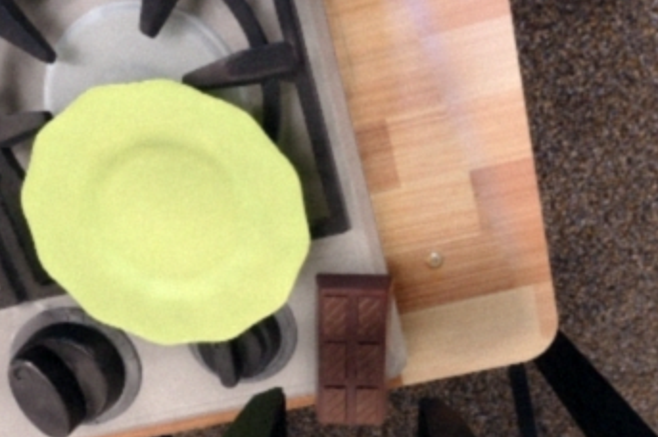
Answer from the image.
In the real world, how long is the brown chocolate bar @ <346, 307> (inches)?
around 2.6 inches
Does the yellow green plate @ <215, 200> stretch wider than 7.3 inches? Answer yes or no.
no
From the camera, how far is the stove knob @ <70, 357> (inches)?
around 6.5 inches
how wide is the brown chocolate bar @ <346, 307>, more than 0.5 inches? Answer yes or no.
yes
Please tell me the depth of the yellow green plate @ <215, 200> as seen from the camera. Answer in inches.
around 5.5 inches
